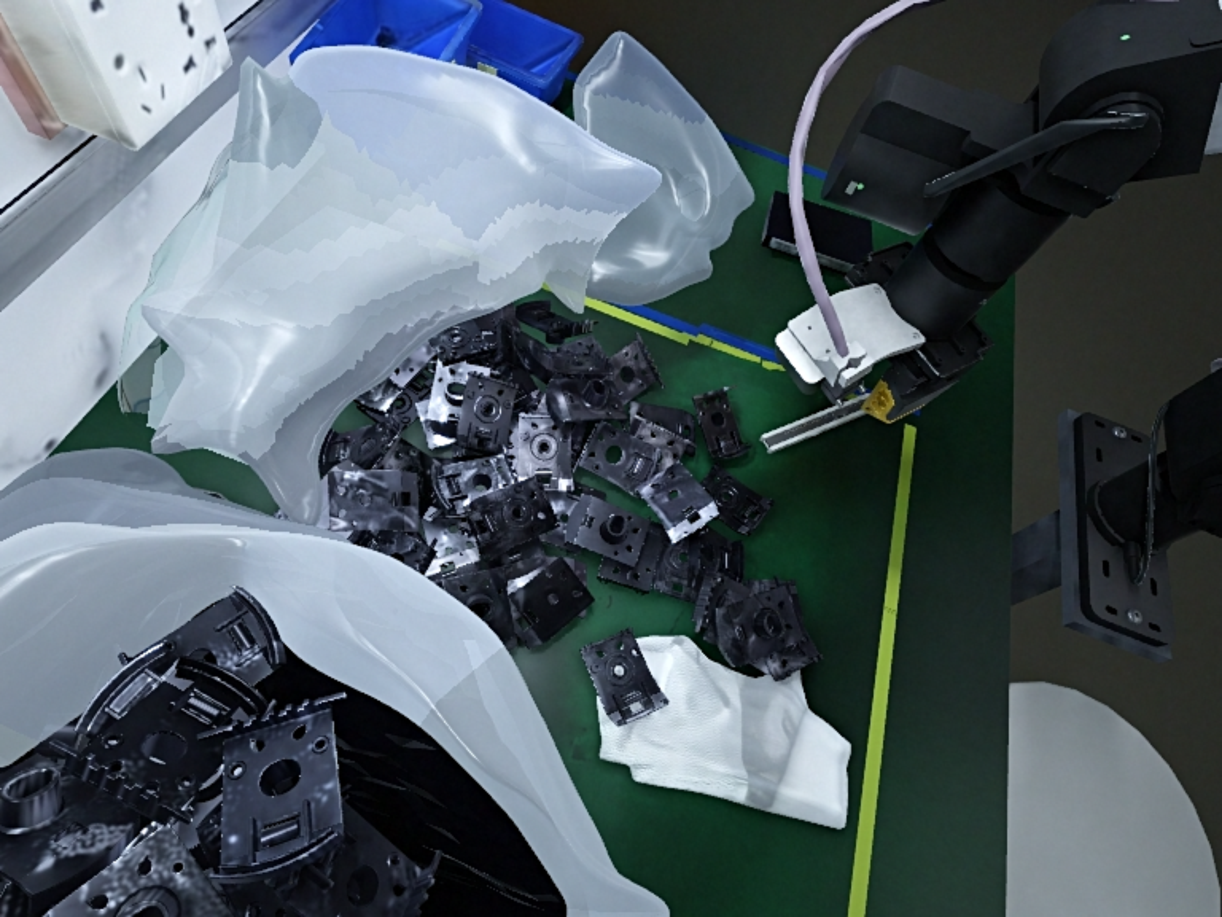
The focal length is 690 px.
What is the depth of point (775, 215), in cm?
66.0
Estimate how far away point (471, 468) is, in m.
0.453
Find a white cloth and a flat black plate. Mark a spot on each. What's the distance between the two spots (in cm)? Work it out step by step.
White cloth: at (710, 712), depth: about 42.9 cm
Flat black plate: at (764, 505), depth: about 51.7 cm
Difference in the image plane: about 13.4 cm
Depth difference = 51.7 - 42.9 = 8.8 cm
Distance = sqrt(difference in the image plane^2 + depth difference^2) = sqrt(13.4^2 + 8.8^2) = 16.0 cm
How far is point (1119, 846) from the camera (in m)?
0.725
